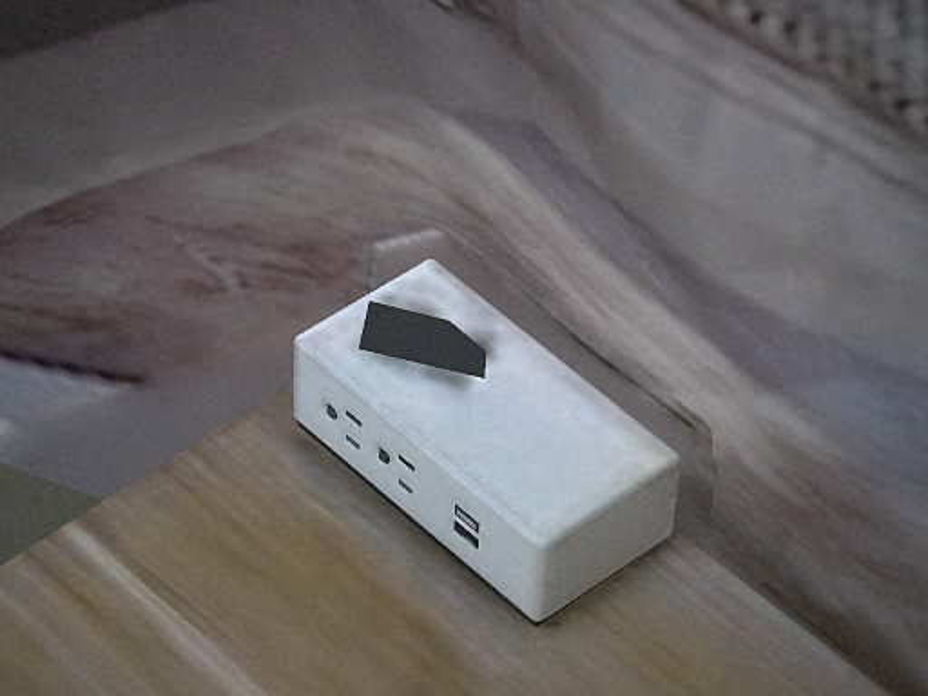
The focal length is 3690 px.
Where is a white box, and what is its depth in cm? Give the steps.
Position in the image: (368, 376)
Opposite edges: (338, 311), (631, 561)
Span in the image = sqrt((631 - 338)^2 + (561 - 311)^2) = 385 px
Real span: about 14.7 cm
Distance from the camera = focal length * real span / span in the image = 3690 * 14.7 / 385 = 140.9 cm
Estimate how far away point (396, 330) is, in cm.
138.7
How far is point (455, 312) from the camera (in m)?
1.395
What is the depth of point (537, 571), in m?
1.324
